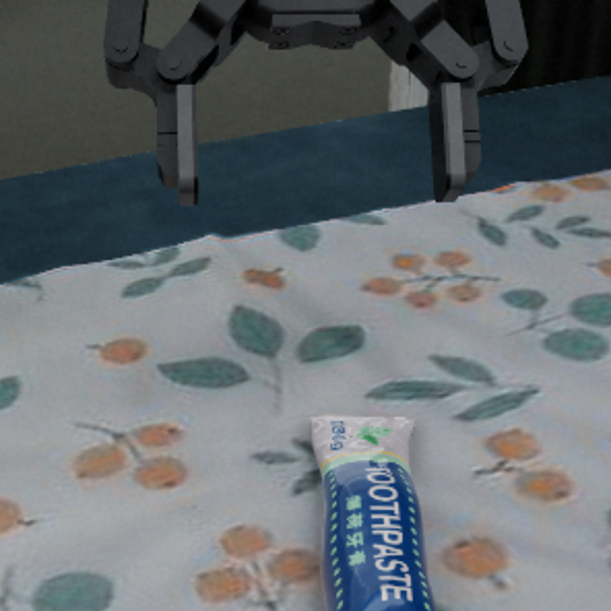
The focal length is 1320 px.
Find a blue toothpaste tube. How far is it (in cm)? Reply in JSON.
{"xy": [374, 459], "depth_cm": 53.8}
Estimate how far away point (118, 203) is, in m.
0.782
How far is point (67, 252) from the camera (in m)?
0.733
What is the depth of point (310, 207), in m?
0.771
